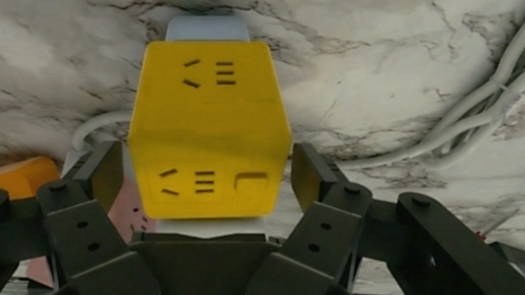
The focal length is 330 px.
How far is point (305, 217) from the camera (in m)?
0.083
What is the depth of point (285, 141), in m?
0.120
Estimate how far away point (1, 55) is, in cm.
19.5
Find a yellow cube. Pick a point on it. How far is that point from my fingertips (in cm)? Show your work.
Where the fingertips would meet: pixel (207, 159), depth ≈ 15.2 cm
Yellow cube: pixel (229, 91), depth ≈ 13.2 cm
Forward = object depth - fingertip depth = 13.2 - 15.2 = -2.0 cm
Right of the fingertips ≈ 0.9 cm
Down from the fingertips ≈ -3.0 cm
Straight-line distance = √(forward² + right² + down²) = √((-2.0)² + 0.9² + (-3.0)²) = 3.7 cm
